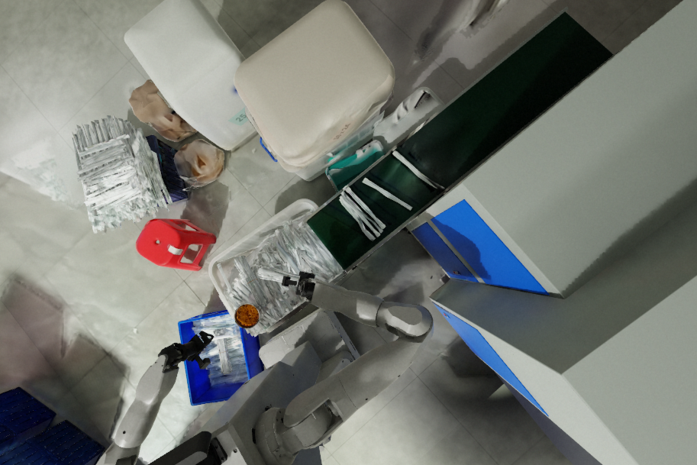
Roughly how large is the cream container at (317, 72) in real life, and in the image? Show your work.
True span ~ 67.6 cm
Opposite edges: (258, 126), (375, 39)
Span in pixels = sqrt((375 - 258)**2 + (126 - 39)**2) = 146 px
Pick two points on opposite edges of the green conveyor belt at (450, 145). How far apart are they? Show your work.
True span ~ 172.1 cm
Opposite edges: (326, 247), (589, 32)
Span in pixels = sqrt((589 - 326)**2 + (247 - 32)**2) = 340 px
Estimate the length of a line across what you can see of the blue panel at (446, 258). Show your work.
True span ~ 37.2 cm
Opposite edges: (419, 226), (465, 280)
Span in pixels = sqrt((465 - 419)**2 + (280 - 226)**2) = 71 px
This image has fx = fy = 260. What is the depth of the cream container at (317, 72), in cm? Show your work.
Depth = focal length * true span / span in pixels = 260 * 67.6 / 146 = 120.4 cm
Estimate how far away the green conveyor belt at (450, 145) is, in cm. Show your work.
Depth = focal length * true span / span in pixels = 260 * 172.1 / 340 = 131.6 cm
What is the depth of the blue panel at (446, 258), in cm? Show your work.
Depth = focal length * true span / span in pixels = 260 * 37.2 / 71 = 136.2 cm
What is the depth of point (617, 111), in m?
0.727
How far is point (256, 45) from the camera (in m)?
1.945
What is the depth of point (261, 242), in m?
1.642
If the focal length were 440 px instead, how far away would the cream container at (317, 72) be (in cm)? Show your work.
Depth = focal length * true span / span in pixels = 440 * 67.6 / 146 = 203.7 cm
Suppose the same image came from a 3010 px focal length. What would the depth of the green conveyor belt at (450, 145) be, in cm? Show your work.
Depth = focal length * true span / span in pixels = 3010 * 172.1 / 340 = 1523.6 cm
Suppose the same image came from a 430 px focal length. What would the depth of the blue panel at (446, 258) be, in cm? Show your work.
Depth = focal length * true span / span in pixels = 430 * 37.2 / 71 = 225.3 cm
